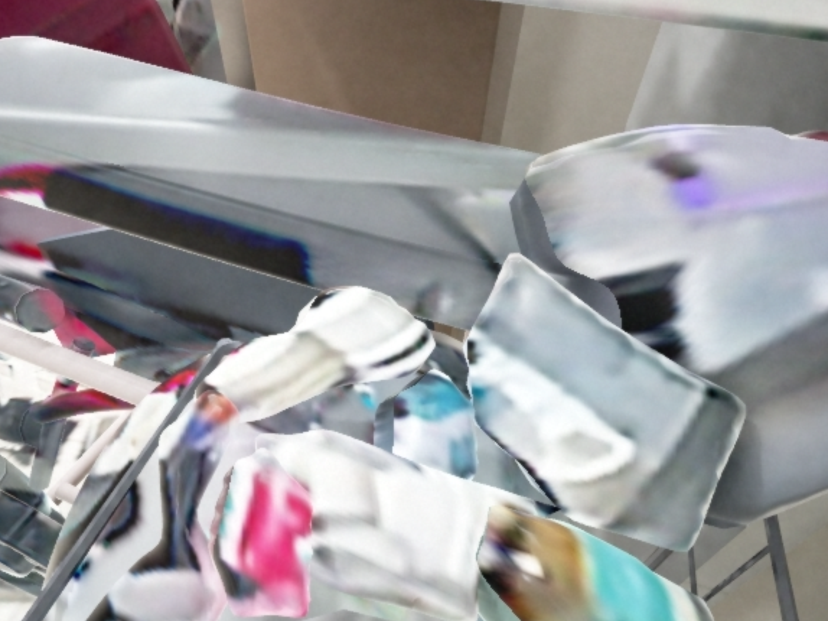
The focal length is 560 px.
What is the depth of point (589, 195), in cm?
18.9
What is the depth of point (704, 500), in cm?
15.1
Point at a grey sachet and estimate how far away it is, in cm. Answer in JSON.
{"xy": [662, 446], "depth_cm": 15.5}
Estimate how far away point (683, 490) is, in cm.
15.2
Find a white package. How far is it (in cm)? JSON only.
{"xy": [365, 513], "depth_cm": 13.7}
